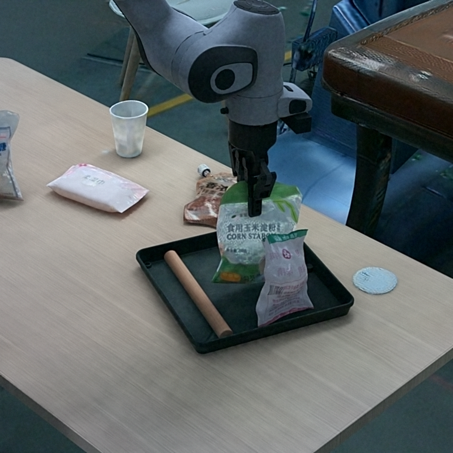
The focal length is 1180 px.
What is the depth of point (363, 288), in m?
1.984
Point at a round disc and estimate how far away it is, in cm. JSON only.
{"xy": [378, 277], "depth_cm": 201.1}
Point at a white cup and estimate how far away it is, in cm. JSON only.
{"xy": [131, 132], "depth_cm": 231.5}
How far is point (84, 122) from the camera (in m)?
2.487
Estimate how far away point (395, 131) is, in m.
2.682
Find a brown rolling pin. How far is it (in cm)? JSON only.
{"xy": [201, 297], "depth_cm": 191.9}
